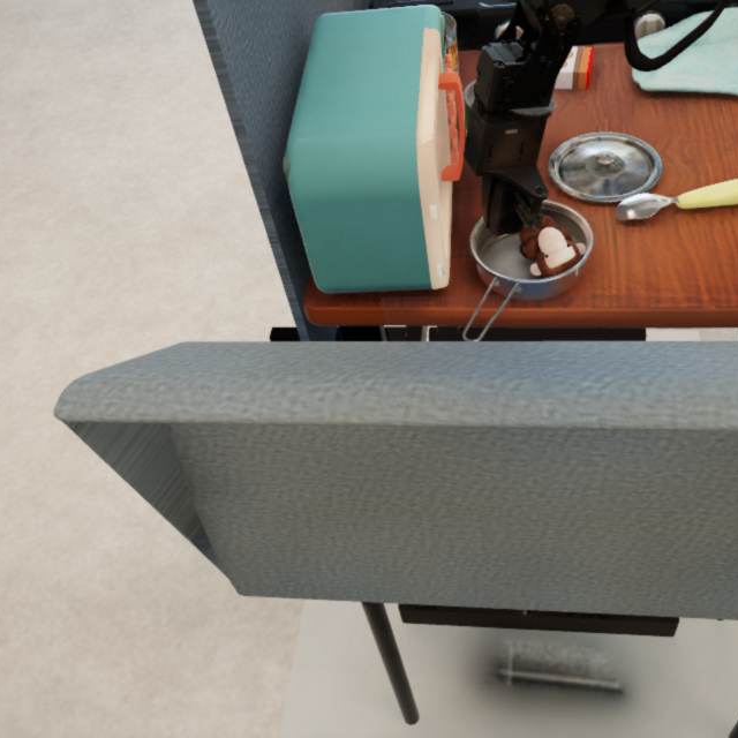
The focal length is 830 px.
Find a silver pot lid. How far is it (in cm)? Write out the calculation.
Position in the image: (602, 158)
Opposite edges: (548, 167), (663, 167)
Span in pixels = 663 - 548 = 115 px
Actual span ≈ 10.0 cm
Depth = focal length * actual span / span in pixels = 830 * 10.0 / 115 = 72.2 cm
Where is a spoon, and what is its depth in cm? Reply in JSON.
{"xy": [707, 194], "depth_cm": 68.7}
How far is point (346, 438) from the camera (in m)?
0.57
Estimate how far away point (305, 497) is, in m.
0.64
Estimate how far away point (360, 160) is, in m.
0.56
